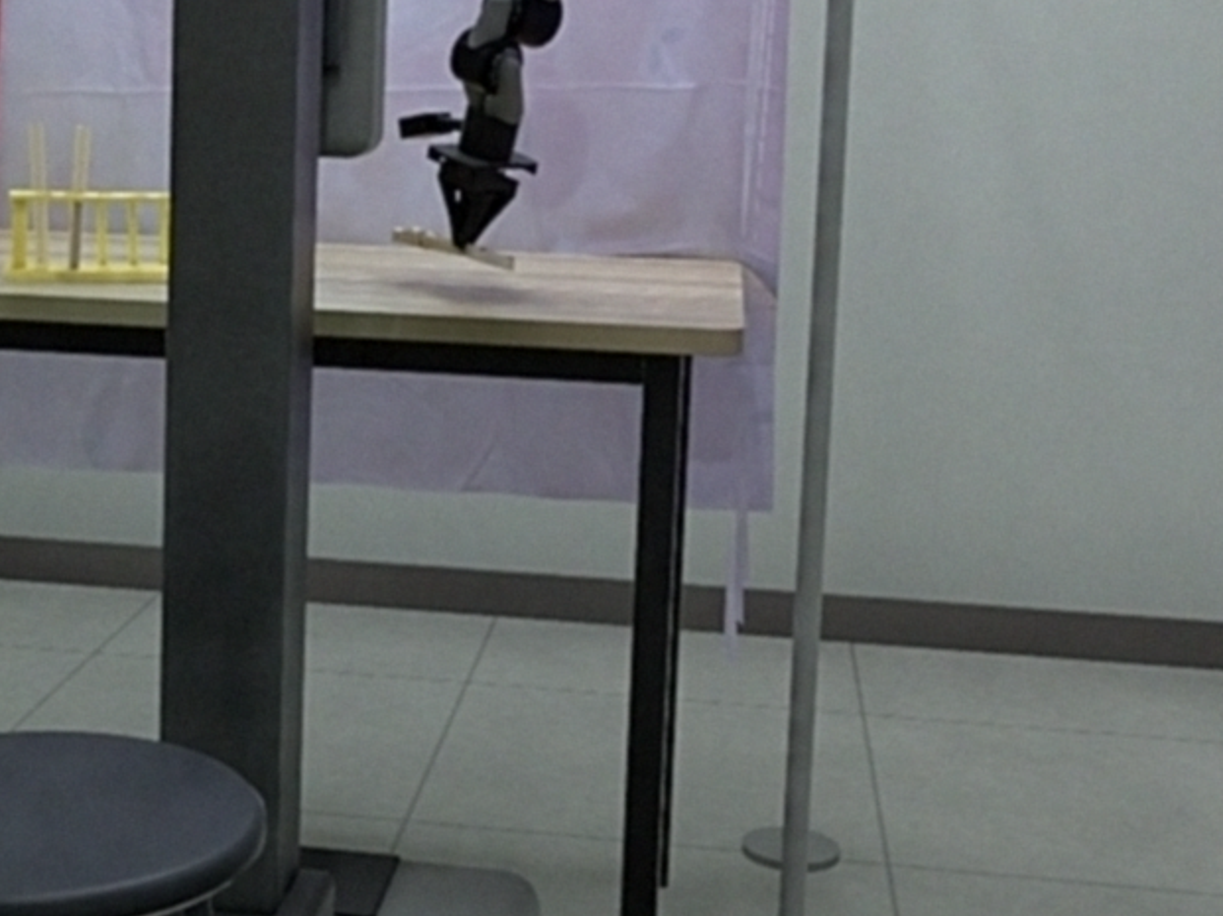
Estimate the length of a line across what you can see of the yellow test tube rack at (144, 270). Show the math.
Actual size ≈ 8.7 cm
Edge pixels: (85, 279), (87, 193)
Size in pixels = sqrt((87 - 85)^2 + (279 - 193)^2) = 86 px
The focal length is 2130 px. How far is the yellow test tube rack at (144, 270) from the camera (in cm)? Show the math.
Distance = focal length * actual size / size in pixels = 2130 * 8.7 / 86 = 215.5 cm
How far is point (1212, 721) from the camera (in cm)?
320.9
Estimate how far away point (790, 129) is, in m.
3.508
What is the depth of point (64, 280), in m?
2.141
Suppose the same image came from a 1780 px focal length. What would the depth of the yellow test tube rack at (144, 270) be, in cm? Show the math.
Distance = focal length * actual size / size in pixels = 1780 * 8.7 / 86 = 180.1 cm
